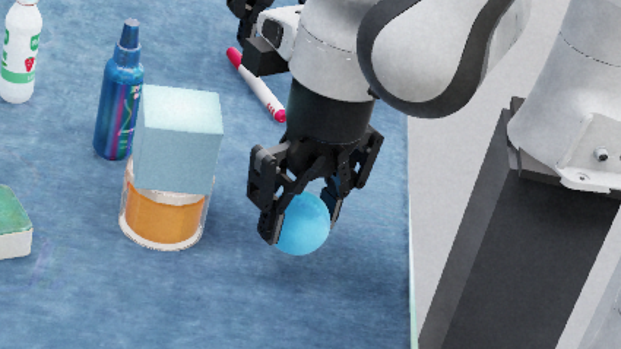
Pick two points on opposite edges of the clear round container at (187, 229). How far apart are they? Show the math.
Physical size: about 8.1 cm
Opposite edges: (119, 209), (202, 228)
Size in pixels = sqrt((202 - 119)^2 + (228 - 209)^2) = 85 px
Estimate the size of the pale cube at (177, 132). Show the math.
Physical size: about 9.6 cm
Opposite edges: (171, 191), (183, 89)
Size in pixels = sqrt((183 - 171)^2 + (191 - 89)^2) = 103 px
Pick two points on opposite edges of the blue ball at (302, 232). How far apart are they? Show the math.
Physical size: about 5.9 cm
Opposite edges: (296, 255), (315, 194)
Size in pixels = sqrt((315 - 296)^2 + (255 - 194)^2) = 64 px
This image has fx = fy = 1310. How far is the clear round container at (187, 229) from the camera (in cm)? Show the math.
Distance from the camera = focal length * physical size / size in pixels = 1310 * 8.1 / 85 = 124.8 cm
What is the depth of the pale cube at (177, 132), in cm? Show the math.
Distance from the camera = focal length * physical size / size in pixels = 1310 * 9.6 / 103 = 122.1 cm
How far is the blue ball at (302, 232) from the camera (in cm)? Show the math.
Distance from the camera = focal length * physical size / size in pixels = 1310 * 5.9 / 64 = 120.8 cm
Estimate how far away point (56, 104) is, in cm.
140.2
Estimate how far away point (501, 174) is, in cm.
154.2
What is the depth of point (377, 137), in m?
1.196
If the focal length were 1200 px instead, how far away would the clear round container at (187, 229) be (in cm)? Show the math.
Distance from the camera = focal length * physical size / size in pixels = 1200 * 8.1 / 85 = 114.4 cm
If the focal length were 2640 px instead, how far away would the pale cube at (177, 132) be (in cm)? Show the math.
Distance from the camera = focal length * physical size / size in pixels = 2640 * 9.6 / 103 = 246.1 cm
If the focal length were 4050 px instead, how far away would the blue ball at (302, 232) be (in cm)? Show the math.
Distance from the camera = focal length * physical size / size in pixels = 4050 * 5.9 / 64 = 373.4 cm
